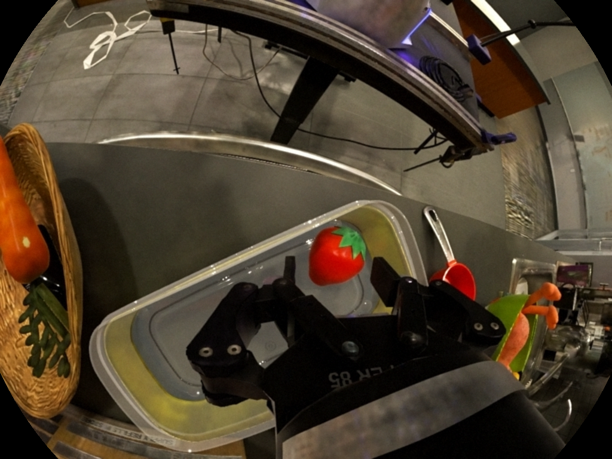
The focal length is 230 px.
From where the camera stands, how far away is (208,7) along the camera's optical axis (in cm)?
17.8

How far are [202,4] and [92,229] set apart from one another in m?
0.289

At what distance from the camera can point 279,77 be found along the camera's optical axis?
1.086 meters

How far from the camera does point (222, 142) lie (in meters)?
0.255

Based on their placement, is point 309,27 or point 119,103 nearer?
point 309,27

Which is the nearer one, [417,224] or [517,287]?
[417,224]

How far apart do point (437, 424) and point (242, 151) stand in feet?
0.964

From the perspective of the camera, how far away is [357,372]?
0.066 metres

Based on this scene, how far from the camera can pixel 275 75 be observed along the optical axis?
1079mm

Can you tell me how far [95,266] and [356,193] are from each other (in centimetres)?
25.2

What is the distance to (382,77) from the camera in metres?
0.254

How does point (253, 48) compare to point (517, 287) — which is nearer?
point (517, 287)

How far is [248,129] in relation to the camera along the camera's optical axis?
3.378 ft

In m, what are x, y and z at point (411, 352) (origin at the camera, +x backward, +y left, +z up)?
(-0.069, -0.038, -0.044)

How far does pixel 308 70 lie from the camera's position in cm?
40.4

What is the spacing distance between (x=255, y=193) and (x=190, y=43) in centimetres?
142.2

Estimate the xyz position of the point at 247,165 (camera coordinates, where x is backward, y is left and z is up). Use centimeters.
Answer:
(-18.8, 4.9, 5.4)
